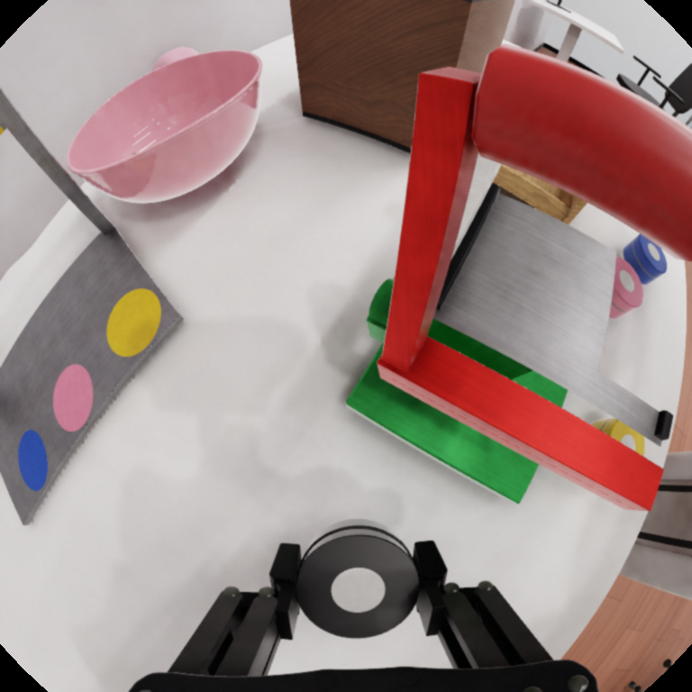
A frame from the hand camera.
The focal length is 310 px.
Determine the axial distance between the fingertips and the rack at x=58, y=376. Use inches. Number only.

2.4

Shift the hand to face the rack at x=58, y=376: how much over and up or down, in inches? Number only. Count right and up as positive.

(-7.8, 2.2)

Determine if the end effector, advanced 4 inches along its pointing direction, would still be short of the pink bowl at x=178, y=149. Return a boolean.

False

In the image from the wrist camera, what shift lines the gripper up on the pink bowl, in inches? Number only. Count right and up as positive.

(-3.6, 7.1)

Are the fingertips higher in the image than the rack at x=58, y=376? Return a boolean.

False

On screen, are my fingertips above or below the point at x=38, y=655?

Above

